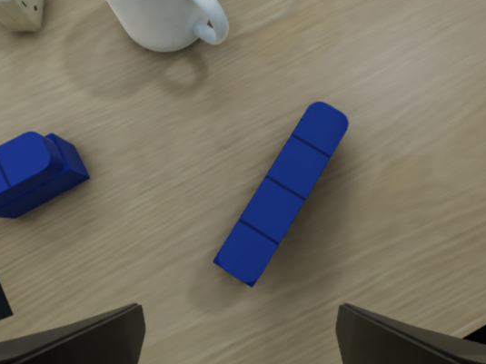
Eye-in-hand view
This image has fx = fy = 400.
In this image, is the blue building block near (251, 238) narrower than 4.8cm? (Y/N) Answer: Y
What is the real-world size of the blue building block near (251, 238) at its longest? Answer: 12.3cm
Give me the depth of the blue building block near (251, 238). Answer: 24.6cm
